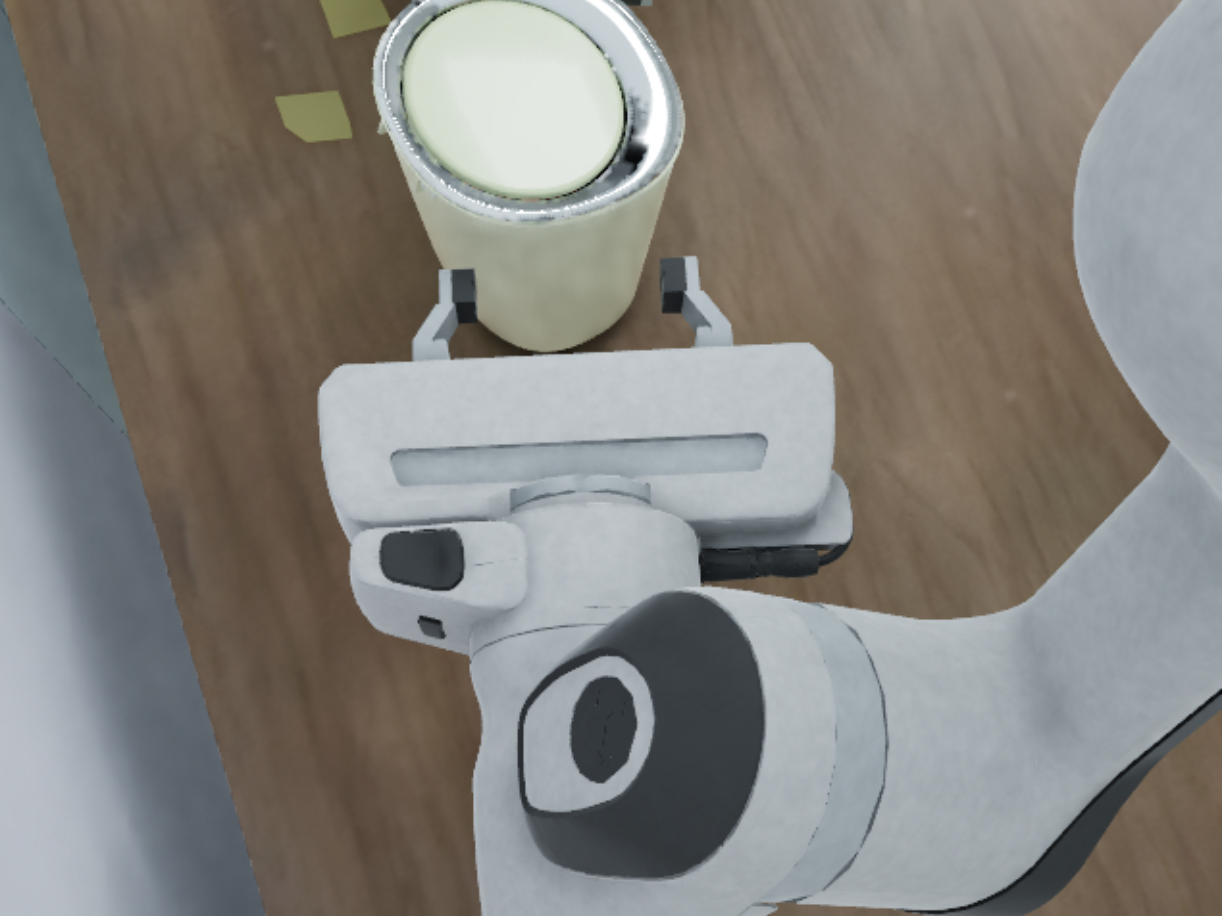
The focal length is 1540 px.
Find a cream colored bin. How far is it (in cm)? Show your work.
Pixel: (528, 43)
Opposite edges: (418, 208), (677, 85)
Apparent size = sqrt((677 - 418)^2 + (208 - 85)^2) = 287 px
Actual size: about 12.1 cm
Distance from the camera = focal length * actual size / apparent size = 1540 * 12.1 / 287 = 64.9 cm
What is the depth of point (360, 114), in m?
0.797
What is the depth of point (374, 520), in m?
0.571
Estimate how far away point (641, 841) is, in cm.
44.6
